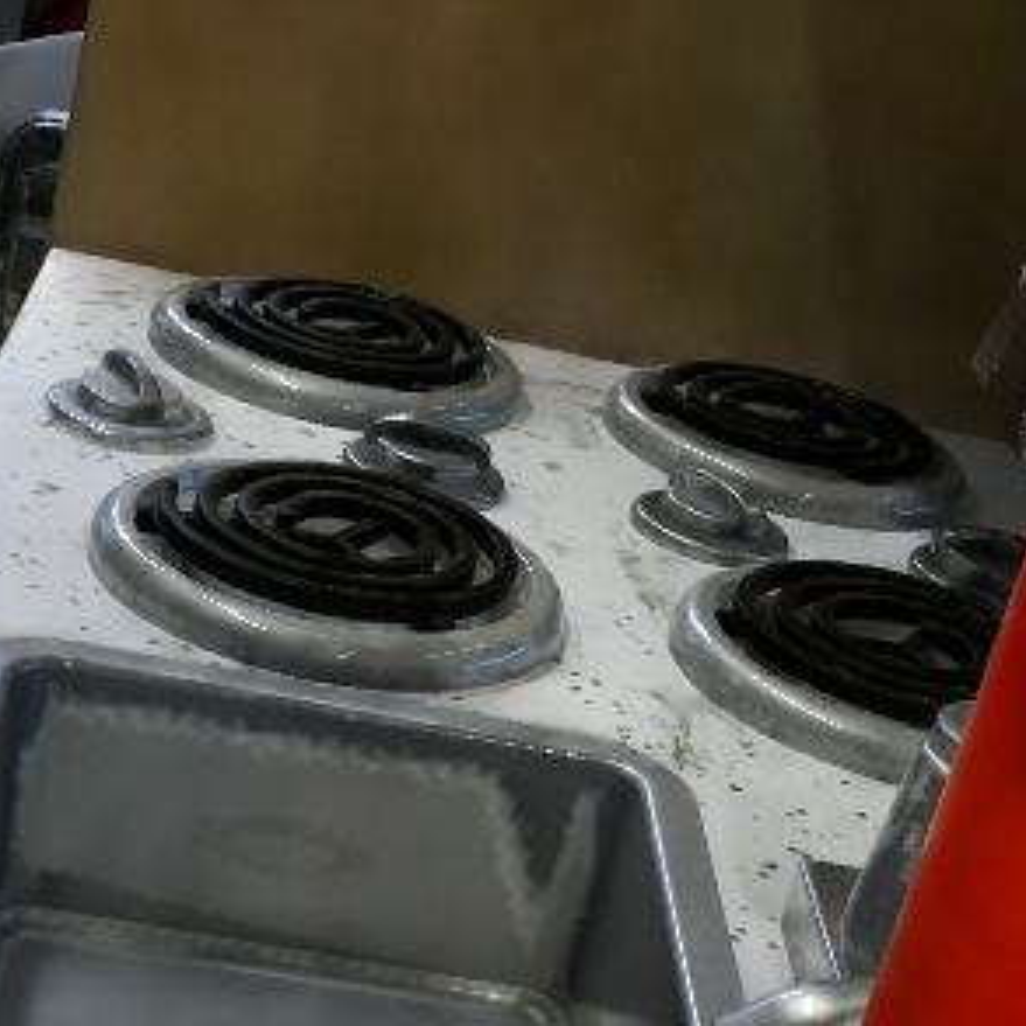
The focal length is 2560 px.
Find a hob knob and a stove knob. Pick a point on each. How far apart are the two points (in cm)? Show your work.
Hob knob: at (695, 509), depth ≈ 81.7 cm
Stove knob: at (141, 404), depth ≈ 78.5 cm
Gap across the image ≈ 17.4 cm
Depth gap = 81.7 - 78.5 = 3.2 cm
Distance = √(gap across the image² + depth gap²) = √(17.4² + 3.2²) = 17.7 cm
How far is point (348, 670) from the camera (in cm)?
65.7
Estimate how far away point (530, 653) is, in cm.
69.1
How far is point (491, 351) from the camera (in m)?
0.931
